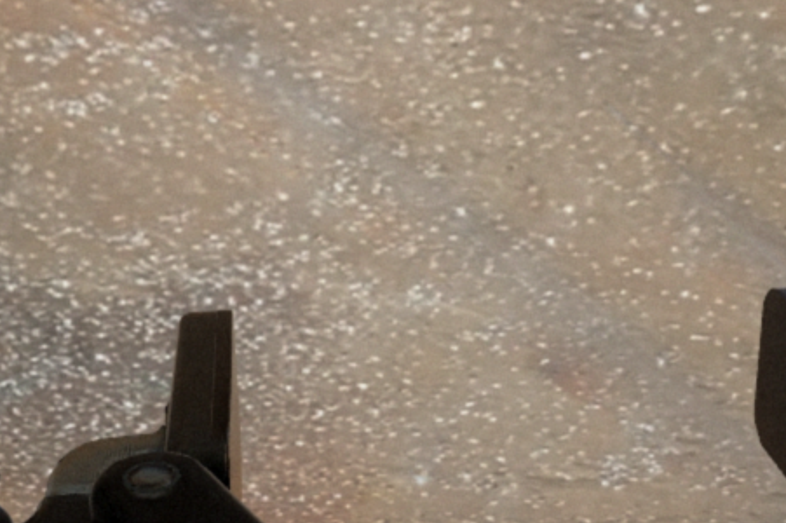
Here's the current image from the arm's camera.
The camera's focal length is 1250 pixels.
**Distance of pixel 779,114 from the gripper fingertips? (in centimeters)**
approximately 26 cm

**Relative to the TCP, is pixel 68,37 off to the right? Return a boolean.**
false

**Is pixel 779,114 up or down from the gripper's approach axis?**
down

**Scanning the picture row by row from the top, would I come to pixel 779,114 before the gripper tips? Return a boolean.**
true

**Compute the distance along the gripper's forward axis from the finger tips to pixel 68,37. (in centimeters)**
approximately 22 cm

